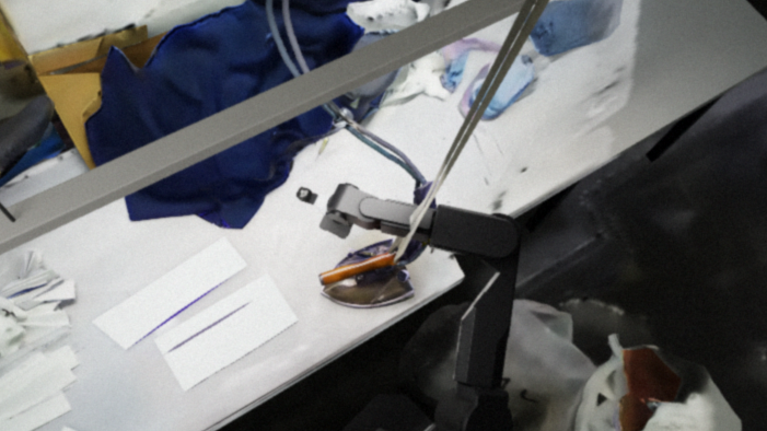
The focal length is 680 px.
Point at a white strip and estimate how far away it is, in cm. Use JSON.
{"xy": [0, 395], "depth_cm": 146.7}
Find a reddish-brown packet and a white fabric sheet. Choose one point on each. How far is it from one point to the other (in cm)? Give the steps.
Reddish-brown packet: pixel (643, 372), depth: about 182.1 cm
White fabric sheet: pixel (242, 330), depth: about 157.3 cm
Offset across the image: about 103.9 cm
Depth offset = 182.1 - 157.3 = 24.8 cm
Straight-line distance = sqrt(offset across the image^2 + depth offset^2) = sqrt(103.9^2 + 24.8^2) = 106.8 cm
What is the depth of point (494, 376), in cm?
132.0
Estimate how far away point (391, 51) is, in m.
1.12
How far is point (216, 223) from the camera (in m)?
1.67
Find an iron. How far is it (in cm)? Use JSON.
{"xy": [357, 277], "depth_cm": 159.8}
